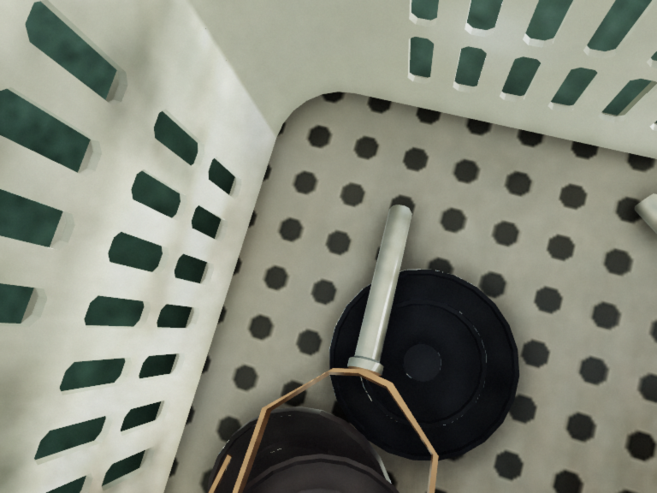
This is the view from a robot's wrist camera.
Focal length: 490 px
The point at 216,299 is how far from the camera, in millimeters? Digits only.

188

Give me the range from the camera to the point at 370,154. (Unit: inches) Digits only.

7.8

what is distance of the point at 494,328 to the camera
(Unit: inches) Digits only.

7.0

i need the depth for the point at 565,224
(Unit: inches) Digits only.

7.2

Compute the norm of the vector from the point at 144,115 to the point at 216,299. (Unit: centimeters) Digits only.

8.7

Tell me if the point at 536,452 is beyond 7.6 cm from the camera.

Yep

